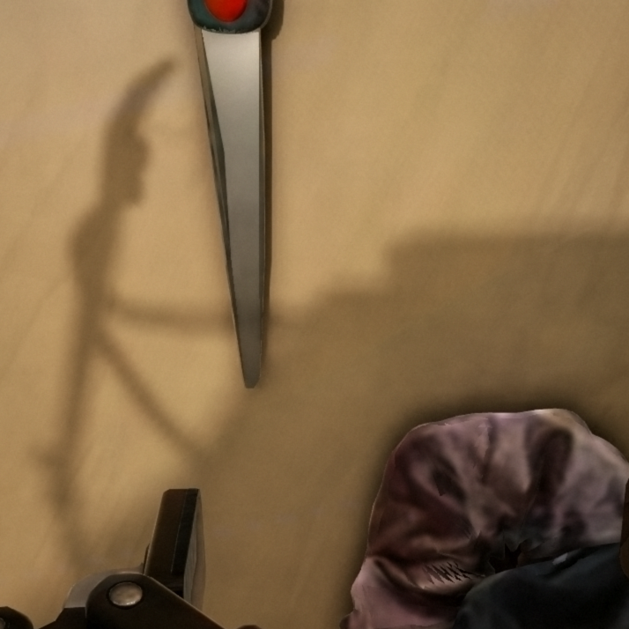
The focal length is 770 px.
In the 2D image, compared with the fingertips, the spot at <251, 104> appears higher.
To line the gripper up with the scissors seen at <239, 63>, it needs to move 0.037 m left.
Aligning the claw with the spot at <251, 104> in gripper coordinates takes 0.034 m left and 0.085 m up.
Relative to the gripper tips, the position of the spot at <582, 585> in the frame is lower.
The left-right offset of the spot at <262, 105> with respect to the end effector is 0.031 m left.
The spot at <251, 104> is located 0.105 m from the end effector's fingertips.
